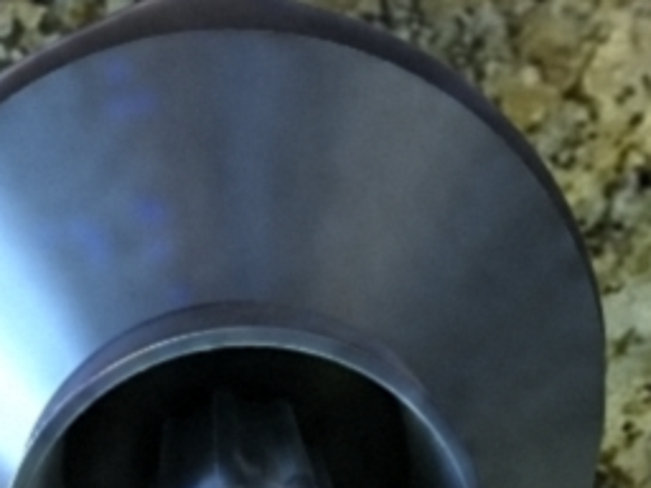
The photo places pixel (x=174, y=54) at a depth of 11.9 cm.
Given pixel (x=222, y=80) and the grey lid at pixel (x=278, y=296), the farther one from the lens is pixel (x=222, y=80).
The camera sees pixel (x=169, y=438) at a depth of 10.5 cm.
In the comparison between pixel (x=125, y=352) and pixel (x=41, y=95), the closer to the camera is pixel (x=125, y=352).
Straight-line distance, pixel (x=125, y=352) to the grey lid at pixel (x=278, y=296): 2.0 cm.
The distance between the lens and pixel (x=174, y=82) is 11.6 cm.
The distance between the lens and pixel (x=303, y=283) is 9.8 cm.
